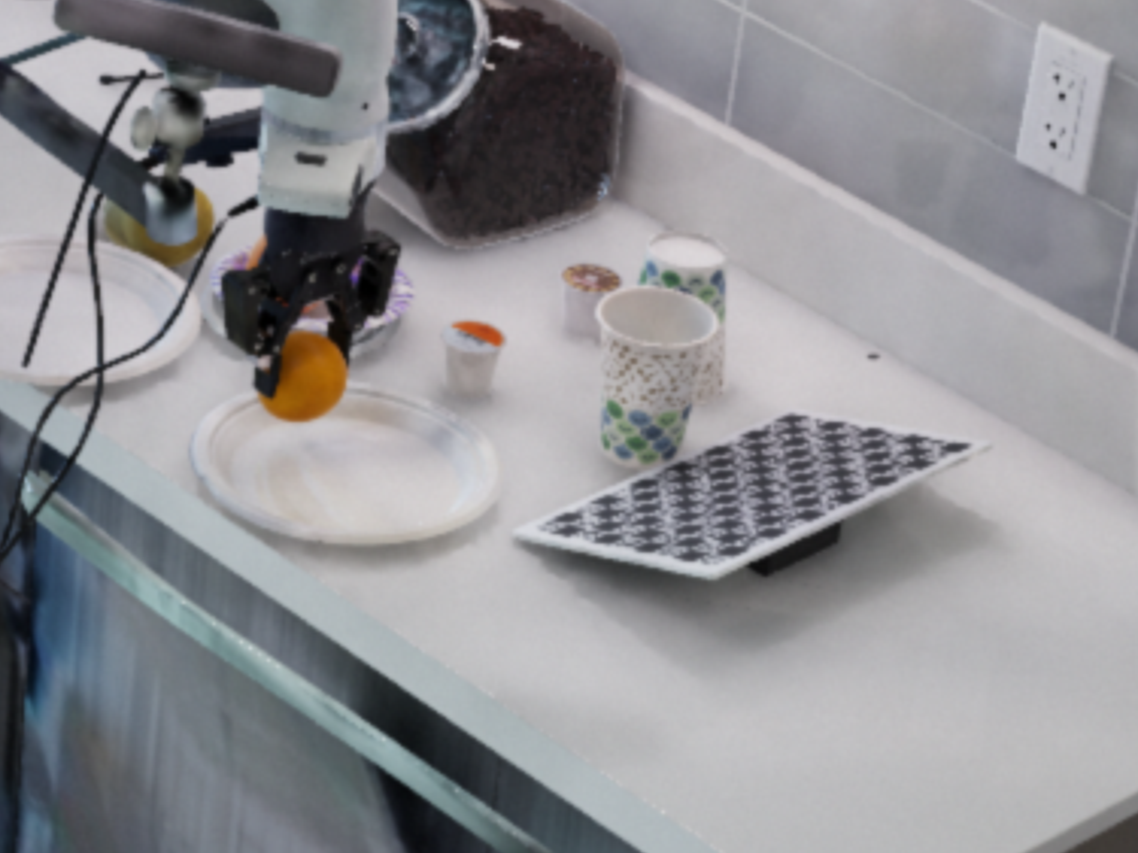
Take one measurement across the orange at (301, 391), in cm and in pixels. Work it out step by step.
True size ~ 6.4 cm
Edge pixels: (287, 421), (327, 340)
Size in the image = sqrt((327 - 287)**2 + (421 - 340)**2) = 90 px
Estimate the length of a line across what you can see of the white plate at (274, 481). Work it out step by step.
True size ~ 22.3 cm
Edge pixels: (191, 461), (502, 461)
Size in the image = 502 - 191 = 311 px
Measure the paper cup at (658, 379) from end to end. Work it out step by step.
True size ~ 13.0 cm
Edge pixels: (658, 289), (658, 466)
Size in the image = 466 - 289 = 177 px
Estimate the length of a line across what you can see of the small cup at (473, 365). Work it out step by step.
True size ~ 5.7 cm
Edge pixels: (473, 321), (473, 397)
Size in the image = 397 - 321 = 76 px
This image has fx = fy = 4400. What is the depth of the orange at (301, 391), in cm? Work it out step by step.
Depth = focal length * true size / size in the image = 4400 * 6.4 / 90 = 312.9 cm
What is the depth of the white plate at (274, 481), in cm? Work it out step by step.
Depth = focal length * true size / size in the image = 4400 * 22.3 / 311 = 315.5 cm
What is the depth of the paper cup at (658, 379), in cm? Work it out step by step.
Depth = focal length * true size / size in the image = 4400 * 13.0 / 177 = 323.2 cm
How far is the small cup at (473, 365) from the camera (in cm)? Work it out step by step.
Depth = focal length * true size / size in the image = 4400 * 5.7 / 76 = 330.0 cm
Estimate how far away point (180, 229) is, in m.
2.648
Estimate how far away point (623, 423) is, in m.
3.201
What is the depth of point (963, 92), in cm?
330.9
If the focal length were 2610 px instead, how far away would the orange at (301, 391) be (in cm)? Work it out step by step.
Depth = focal length * true size / size in the image = 2610 * 6.4 / 90 = 185.6 cm
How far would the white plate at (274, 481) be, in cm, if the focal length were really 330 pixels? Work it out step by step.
Depth = focal length * true size / size in the image = 330 * 22.3 / 311 = 23.7 cm
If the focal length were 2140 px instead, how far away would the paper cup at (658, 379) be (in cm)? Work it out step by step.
Depth = focal length * true size / size in the image = 2140 * 13.0 / 177 = 157.2 cm
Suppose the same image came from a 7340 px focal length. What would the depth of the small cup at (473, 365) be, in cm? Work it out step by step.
Depth = focal length * true size / size in the image = 7340 * 5.7 / 76 = 550.5 cm
